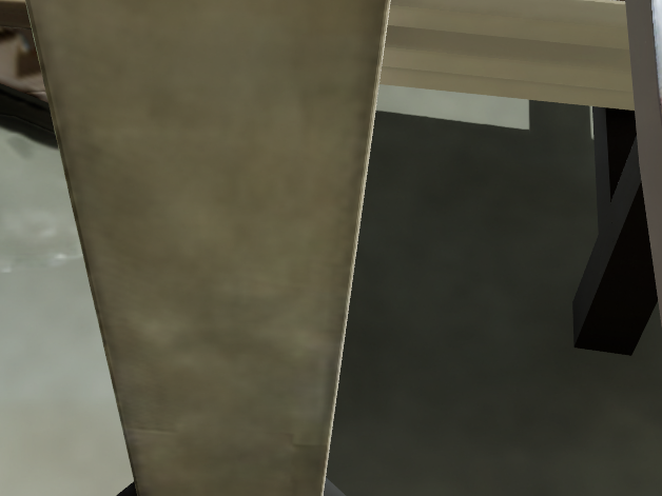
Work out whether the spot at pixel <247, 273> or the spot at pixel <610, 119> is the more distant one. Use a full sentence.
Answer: For the spot at pixel <247, 273> versus the spot at pixel <610, 119>, the deeper object is the spot at pixel <610, 119>.
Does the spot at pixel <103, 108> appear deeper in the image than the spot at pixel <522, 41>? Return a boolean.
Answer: false
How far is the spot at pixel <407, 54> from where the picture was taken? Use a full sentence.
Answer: The distance between the lens and the spot at pixel <407, 54> is 31.9 inches.
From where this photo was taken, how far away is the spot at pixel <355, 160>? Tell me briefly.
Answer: The depth of the spot at pixel <355, 160> is 3.7 inches.
